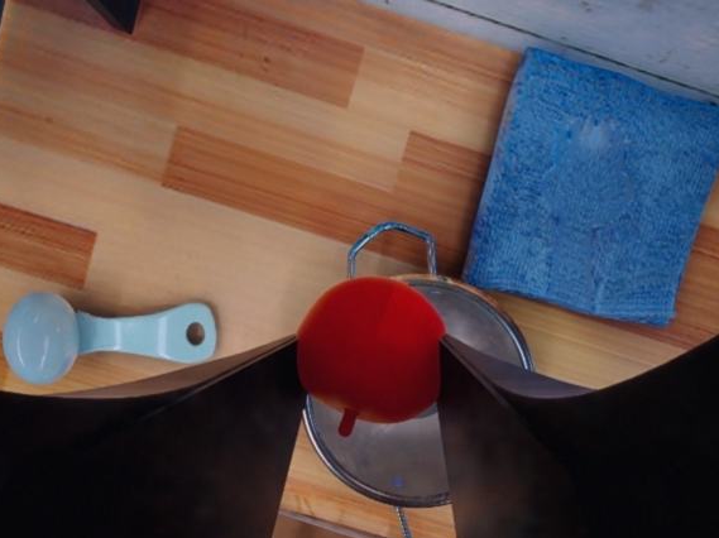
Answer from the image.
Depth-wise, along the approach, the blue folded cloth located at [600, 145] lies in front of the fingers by 3.6 inches.
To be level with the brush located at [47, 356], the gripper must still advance 0.7 inches.
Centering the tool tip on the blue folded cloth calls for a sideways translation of 3.9 inches right.
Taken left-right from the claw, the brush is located 5.4 inches left.
